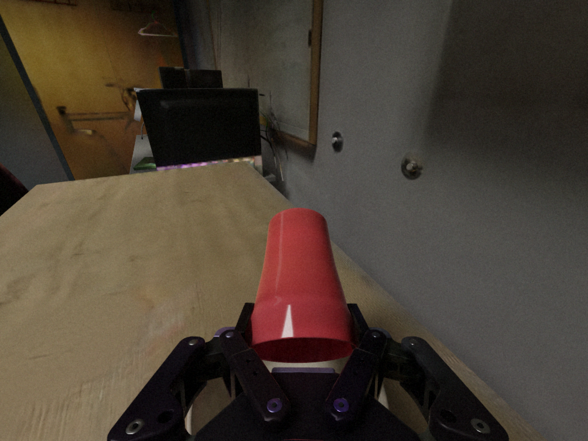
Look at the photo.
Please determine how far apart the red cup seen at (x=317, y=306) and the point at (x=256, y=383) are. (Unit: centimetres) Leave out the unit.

5.8

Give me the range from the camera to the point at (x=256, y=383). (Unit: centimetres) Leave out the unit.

10.4

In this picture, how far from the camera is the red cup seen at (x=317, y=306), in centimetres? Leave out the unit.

15.1

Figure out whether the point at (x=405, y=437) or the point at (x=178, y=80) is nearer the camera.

point at (x=405, y=437)

